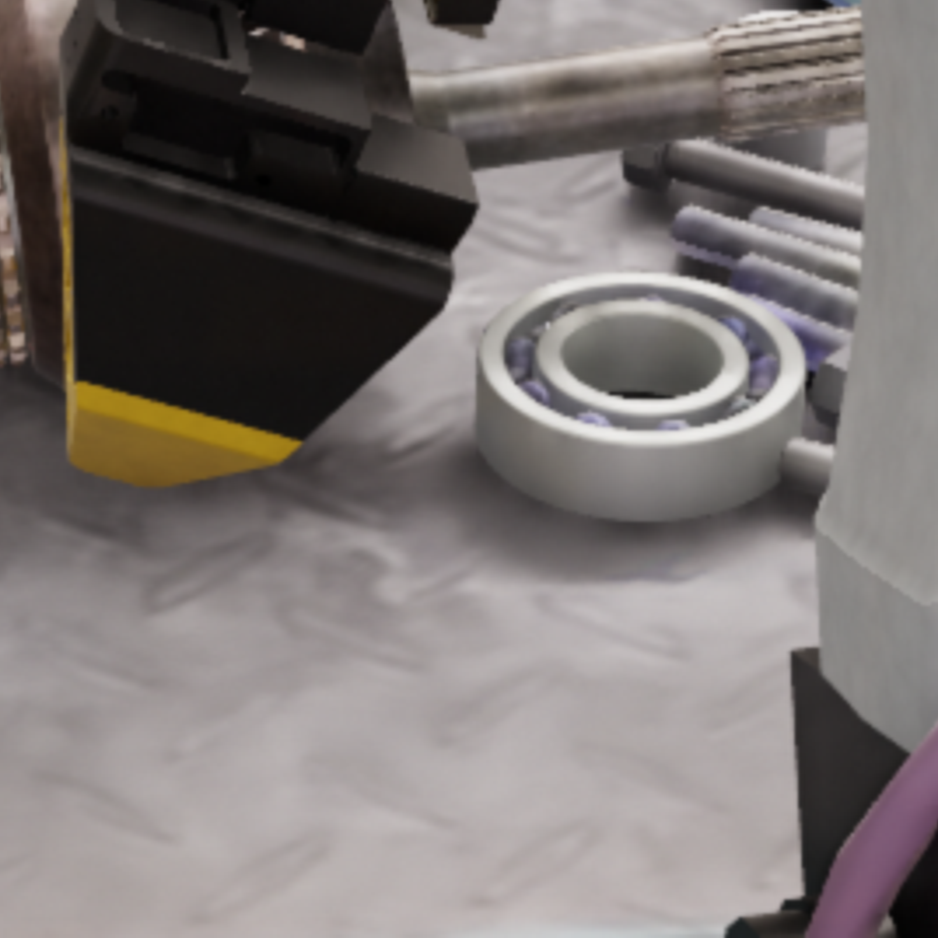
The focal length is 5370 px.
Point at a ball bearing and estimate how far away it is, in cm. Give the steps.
Pixel: (638, 456)
Opposite edges: (476, 397), (805, 397)
Apparent size = 805 - 476 = 329 px
Physical size ≈ 5.1 cm
Distance from the camera = focal length × physical size / apparent size = 5370 × 5.1 / 329 = 83.2 cm
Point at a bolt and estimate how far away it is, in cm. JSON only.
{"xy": [687, 239], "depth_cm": 89.8}
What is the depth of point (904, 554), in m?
0.525
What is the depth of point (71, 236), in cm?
77.7
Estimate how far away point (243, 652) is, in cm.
80.3
